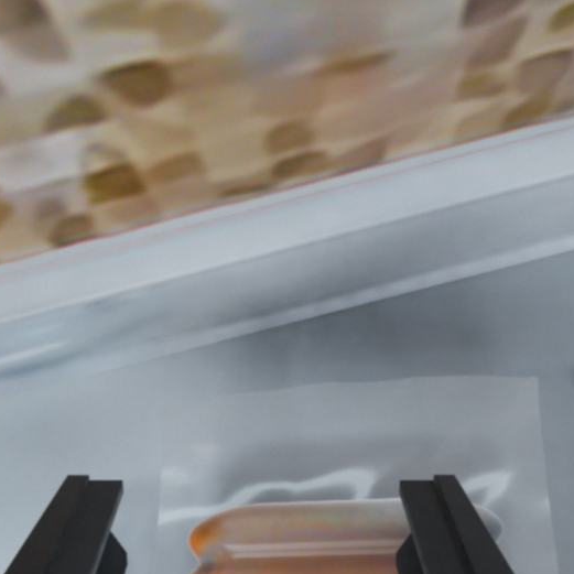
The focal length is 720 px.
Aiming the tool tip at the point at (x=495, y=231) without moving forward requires nine centimetres right and three centimetres up.
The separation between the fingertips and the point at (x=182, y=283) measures eleven centimetres.
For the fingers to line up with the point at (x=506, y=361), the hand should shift ten centimetres right.
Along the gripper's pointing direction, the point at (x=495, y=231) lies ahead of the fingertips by thirteen centimetres.
